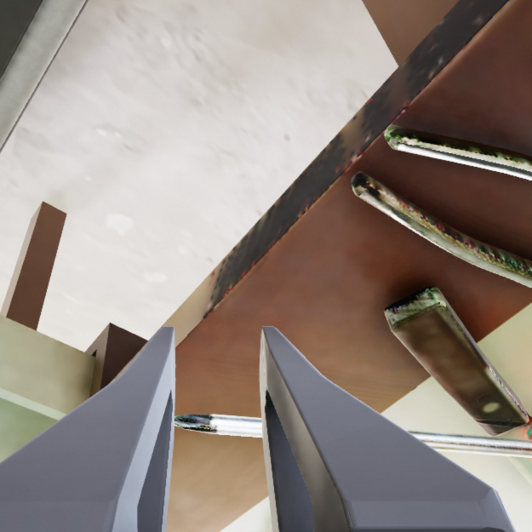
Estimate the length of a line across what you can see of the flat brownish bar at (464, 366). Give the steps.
Real size ≈ 1.9 cm
Edges: (440, 385), (483, 353)
Size in pixels = √((483 - 440)² + (385 - 353)²) = 54 px
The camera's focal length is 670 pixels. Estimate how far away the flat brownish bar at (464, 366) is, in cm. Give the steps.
Distance from the camera = focal length · real size / size in pixels = 670 · 1.9 / 54 = 23.6 cm
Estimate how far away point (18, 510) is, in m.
0.075
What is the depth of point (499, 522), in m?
0.075
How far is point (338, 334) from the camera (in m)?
0.245
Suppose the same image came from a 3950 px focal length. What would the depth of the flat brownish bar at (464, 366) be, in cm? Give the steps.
Distance from the camera = focal length · real size / size in pixels = 3950 · 1.9 / 54 = 139.0 cm
